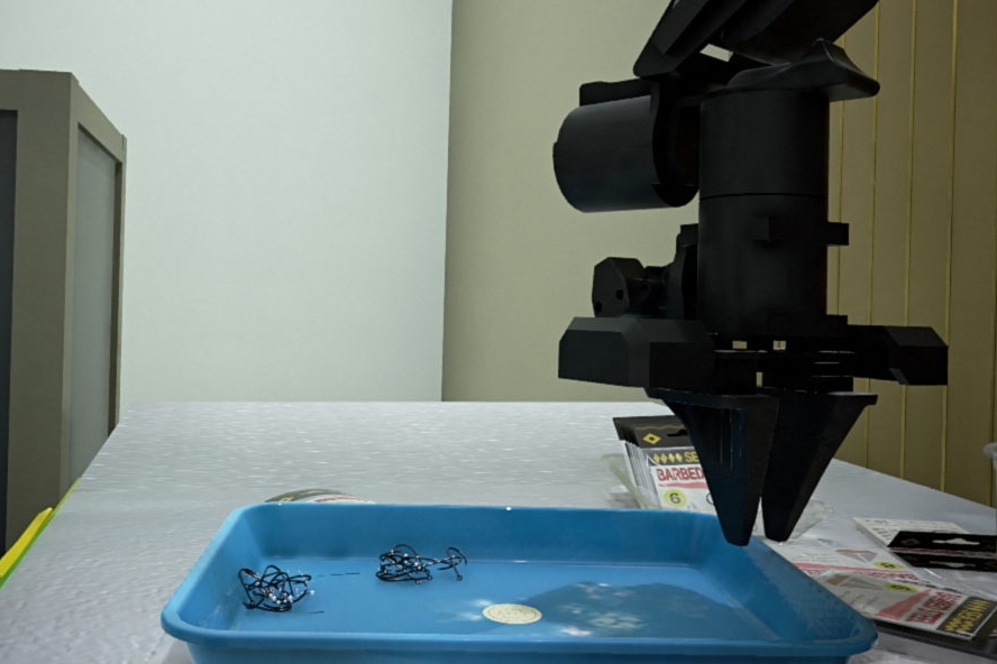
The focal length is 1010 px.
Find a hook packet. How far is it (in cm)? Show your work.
Position in the image: (904, 532)
Opposite edges: (866, 531), (996, 538)
Span in pixels = sqrt((996 - 866)**2 + (538 - 531)**2) = 130 px
Actual span ~ 7.9 cm
Depth = focal length * actual span / span in pixels = 1010 * 7.9 / 130 = 61.4 cm
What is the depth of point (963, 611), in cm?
45.4
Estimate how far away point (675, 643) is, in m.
0.362
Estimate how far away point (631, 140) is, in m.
0.486
